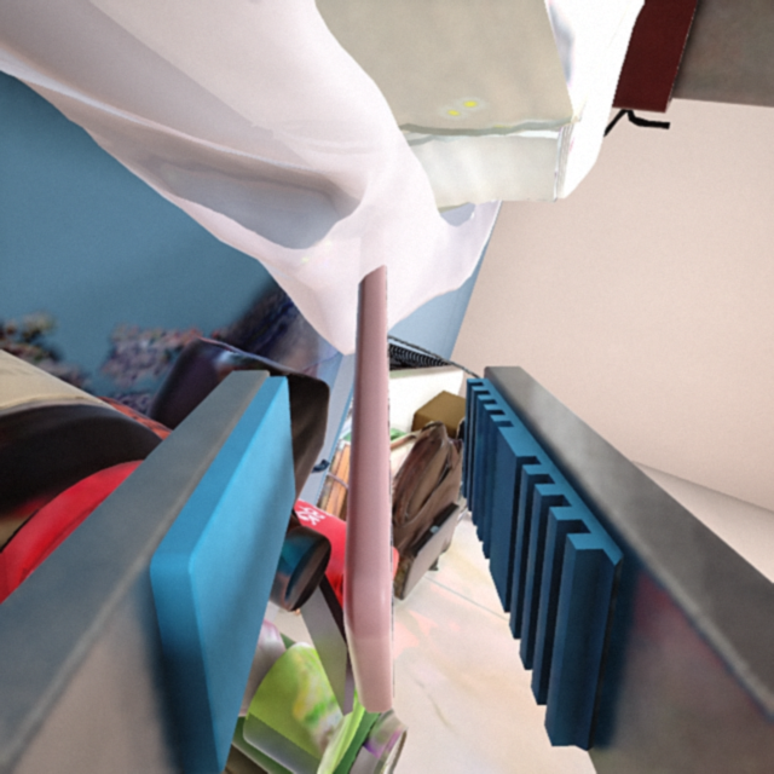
Q: I need to point straight at pixel (186, 248). How much left/right, how much up/down? Measure in cm.
A: left: 7.1 cm, then up: 2.4 cm
Q: How much more forward travel do the fingers need to be level with pixel (186, 248)? Measure in cm.
A: about 13.0 cm
Q: What tool-frame translation puts the tip on pixel (185, 234)? Measure in cm.
A: left: 7.1 cm, then up: 2.9 cm, then forward: 12.9 cm
Q: How far off are the gripper fingertips from pixel (174, 365)? Measure in cm.
A: about 15.3 cm
